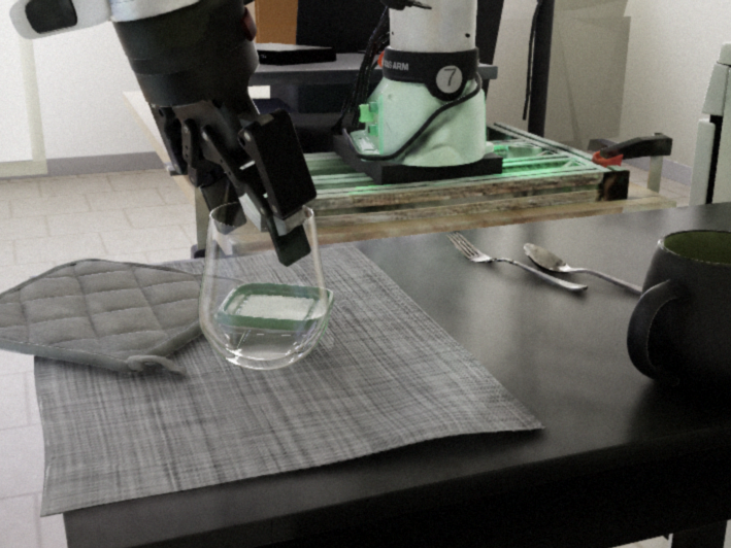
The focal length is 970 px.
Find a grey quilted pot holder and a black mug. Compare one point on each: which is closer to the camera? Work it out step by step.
Grey quilted pot holder: pixel (85, 329), depth ≈ 81.3 cm
Black mug: pixel (687, 312), depth ≈ 68.7 cm
Comparison: 68.7 < 81.3
Closer to the camera: black mug
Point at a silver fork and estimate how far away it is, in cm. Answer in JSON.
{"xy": [468, 254], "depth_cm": 103.0}
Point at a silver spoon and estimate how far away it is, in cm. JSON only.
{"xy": [550, 265], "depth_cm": 100.6}
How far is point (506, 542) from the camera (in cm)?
66.6
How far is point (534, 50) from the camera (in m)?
1.583
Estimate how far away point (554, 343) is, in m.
0.818
